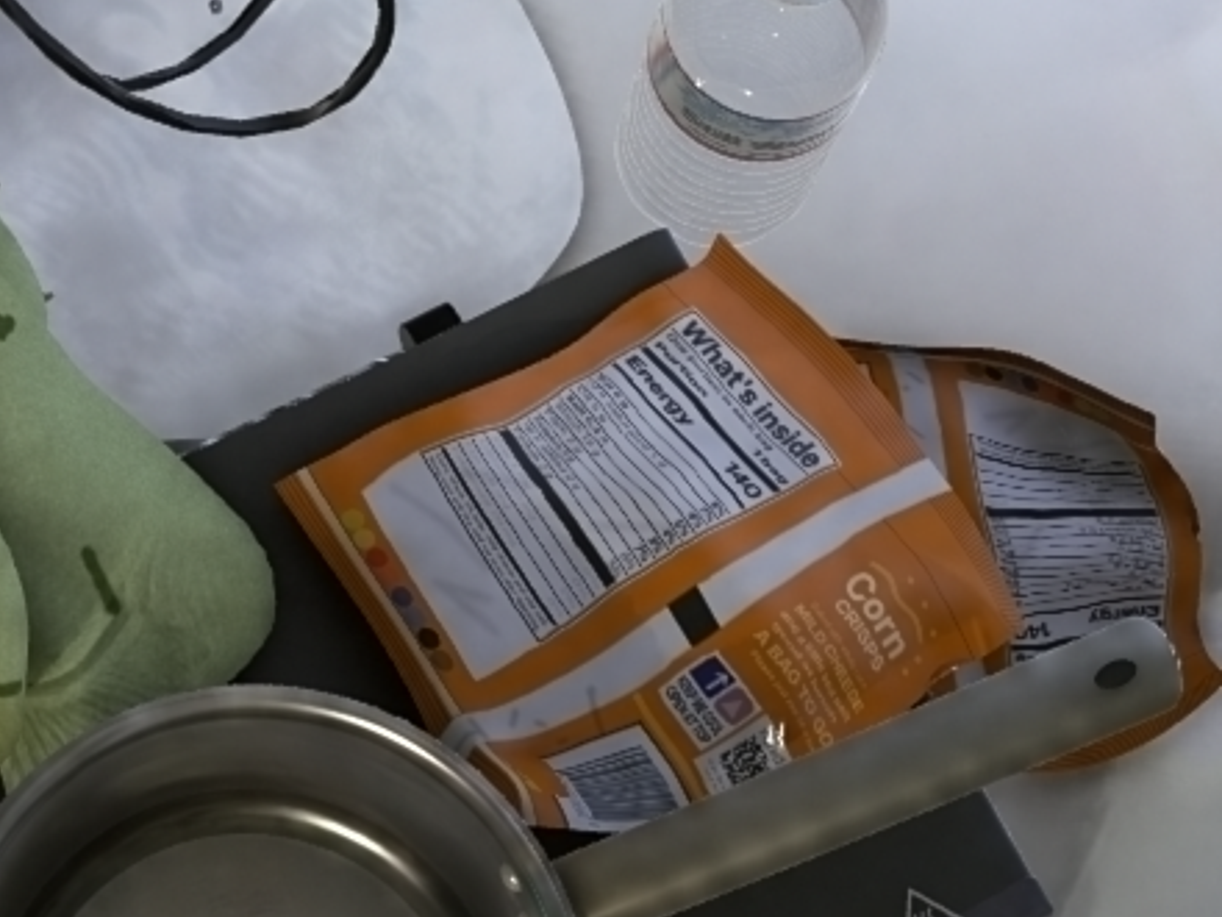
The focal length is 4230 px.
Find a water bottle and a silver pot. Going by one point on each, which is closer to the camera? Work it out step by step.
Water bottle: at (720, 43), depth ≈ 118.6 cm
Silver pot: at (218, 840), depth ≈ 105.6 cm
Comparison: 105.6 < 118.6
Closer: silver pot
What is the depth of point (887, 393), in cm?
126.9
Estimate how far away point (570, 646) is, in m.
1.054
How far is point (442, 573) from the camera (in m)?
1.065
